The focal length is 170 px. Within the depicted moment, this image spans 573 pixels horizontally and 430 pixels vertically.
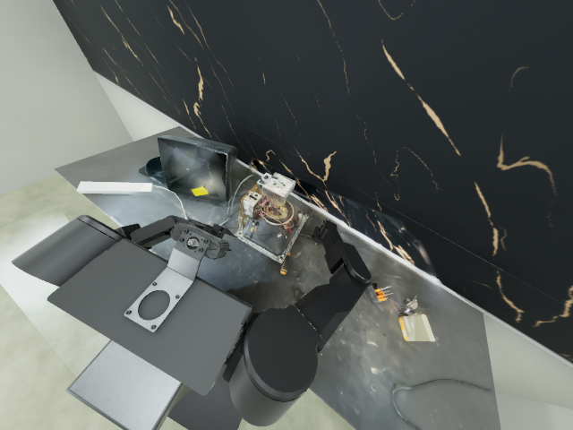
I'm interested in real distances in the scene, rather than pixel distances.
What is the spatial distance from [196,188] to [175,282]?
898 mm

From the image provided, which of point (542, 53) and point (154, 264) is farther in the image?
point (542, 53)

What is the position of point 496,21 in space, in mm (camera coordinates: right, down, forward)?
(501, -462, 399)

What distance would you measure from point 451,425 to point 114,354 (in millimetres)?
1127

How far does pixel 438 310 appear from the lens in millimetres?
885

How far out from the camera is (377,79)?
57.2 cm

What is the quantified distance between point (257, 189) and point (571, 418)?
228.4 centimetres

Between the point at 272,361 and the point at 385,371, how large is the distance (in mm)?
761

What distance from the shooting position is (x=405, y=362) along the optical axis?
0.720 m

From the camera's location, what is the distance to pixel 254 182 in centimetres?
117.3

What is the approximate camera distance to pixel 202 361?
0.738 ft

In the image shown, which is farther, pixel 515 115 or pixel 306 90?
pixel 306 90

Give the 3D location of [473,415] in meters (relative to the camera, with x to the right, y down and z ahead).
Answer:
(0.738, 0.791, 0.661)

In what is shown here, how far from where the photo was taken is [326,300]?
15.38 inches

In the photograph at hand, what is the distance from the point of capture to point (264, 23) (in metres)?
0.645

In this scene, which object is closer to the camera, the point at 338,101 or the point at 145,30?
the point at 338,101

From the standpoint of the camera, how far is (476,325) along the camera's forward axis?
877mm
